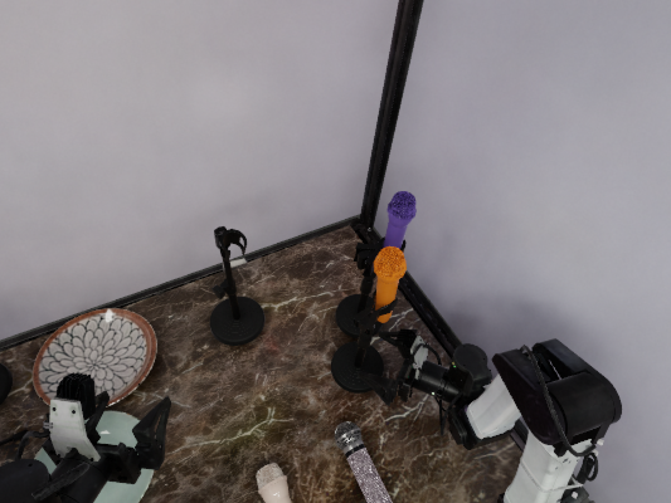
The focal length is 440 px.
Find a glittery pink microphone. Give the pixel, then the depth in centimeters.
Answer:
[350,430], 78.6 centimeters

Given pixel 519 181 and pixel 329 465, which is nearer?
pixel 519 181

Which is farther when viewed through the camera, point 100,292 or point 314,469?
point 100,292

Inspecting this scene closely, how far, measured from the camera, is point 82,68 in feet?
2.05

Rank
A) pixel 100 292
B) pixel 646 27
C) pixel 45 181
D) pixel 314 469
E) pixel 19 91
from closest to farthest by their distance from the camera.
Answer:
1. pixel 646 27
2. pixel 19 91
3. pixel 45 181
4. pixel 314 469
5. pixel 100 292

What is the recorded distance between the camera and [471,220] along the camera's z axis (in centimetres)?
84.1

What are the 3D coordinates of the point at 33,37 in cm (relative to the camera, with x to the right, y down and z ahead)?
(-38.1, -27.2, 57.2)

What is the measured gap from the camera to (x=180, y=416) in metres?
0.83

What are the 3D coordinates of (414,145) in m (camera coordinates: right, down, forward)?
(0.171, -0.228, 0.929)

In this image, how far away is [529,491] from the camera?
58.1cm

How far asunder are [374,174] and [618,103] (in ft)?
2.00

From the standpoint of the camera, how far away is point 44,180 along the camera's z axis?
71.7 cm

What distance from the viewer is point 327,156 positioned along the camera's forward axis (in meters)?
0.99

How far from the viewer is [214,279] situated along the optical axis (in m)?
1.03

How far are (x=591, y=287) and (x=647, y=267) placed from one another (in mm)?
98

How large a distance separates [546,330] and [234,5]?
732mm

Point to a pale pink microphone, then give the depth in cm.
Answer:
(278,486), 72.7 cm

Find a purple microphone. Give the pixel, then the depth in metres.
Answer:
(404, 214), 0.724 metres

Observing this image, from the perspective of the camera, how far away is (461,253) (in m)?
0.90

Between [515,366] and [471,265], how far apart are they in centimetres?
37.7

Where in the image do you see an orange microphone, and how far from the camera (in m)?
(390, 276), 0.646 m
